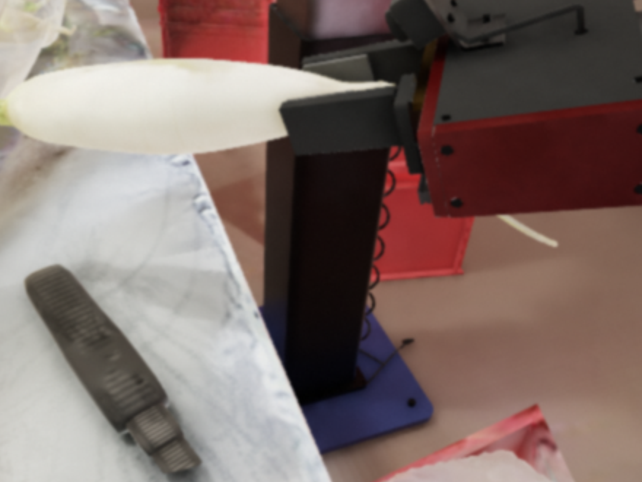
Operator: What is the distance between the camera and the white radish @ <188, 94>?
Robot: ~322 millimeters.
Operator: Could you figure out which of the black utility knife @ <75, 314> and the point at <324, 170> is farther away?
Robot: The point at <324, 170>.
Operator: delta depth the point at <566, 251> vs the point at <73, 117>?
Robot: ~1489 millimeters.
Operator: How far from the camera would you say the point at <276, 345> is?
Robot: ~1275 millimeters.
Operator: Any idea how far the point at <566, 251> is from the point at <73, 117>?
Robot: ~1710 millimeters.
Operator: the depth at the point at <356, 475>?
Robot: ~1207 millimeters.
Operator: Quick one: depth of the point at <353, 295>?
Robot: ~1180 millimeters.
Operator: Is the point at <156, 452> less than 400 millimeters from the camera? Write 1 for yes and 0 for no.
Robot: 1
